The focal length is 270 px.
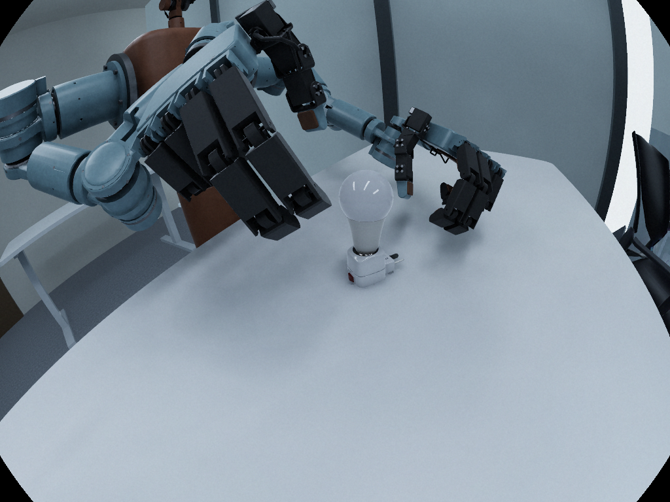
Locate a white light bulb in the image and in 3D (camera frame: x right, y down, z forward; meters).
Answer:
(360, 208), at (0.026, -0.043, 0.274)

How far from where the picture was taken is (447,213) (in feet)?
0.936

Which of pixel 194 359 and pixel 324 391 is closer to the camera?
pixel 324 391

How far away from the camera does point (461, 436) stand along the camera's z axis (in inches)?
6.38

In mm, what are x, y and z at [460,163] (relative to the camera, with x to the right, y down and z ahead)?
(147, -103, 284)

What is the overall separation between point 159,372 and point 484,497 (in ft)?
1.071

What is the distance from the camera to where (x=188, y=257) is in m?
0.442

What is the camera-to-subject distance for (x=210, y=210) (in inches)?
22.87

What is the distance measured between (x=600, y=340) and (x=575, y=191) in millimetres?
606

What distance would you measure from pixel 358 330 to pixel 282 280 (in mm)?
136

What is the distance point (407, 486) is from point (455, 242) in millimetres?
347

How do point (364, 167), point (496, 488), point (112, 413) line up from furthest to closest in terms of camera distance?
point (364, 167) > point (112, 413) > point (496, 488)

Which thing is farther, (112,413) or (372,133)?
(372,133)

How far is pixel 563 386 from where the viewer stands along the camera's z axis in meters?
0.169

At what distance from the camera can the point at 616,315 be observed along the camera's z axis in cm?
21.1

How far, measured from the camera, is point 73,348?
0.252 m

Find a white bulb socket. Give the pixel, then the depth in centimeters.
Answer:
(375, 272), 32.8 centimeters

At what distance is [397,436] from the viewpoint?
0.570 ft

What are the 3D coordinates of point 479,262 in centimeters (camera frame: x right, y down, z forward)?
(20.7, 1.6, 34.9)
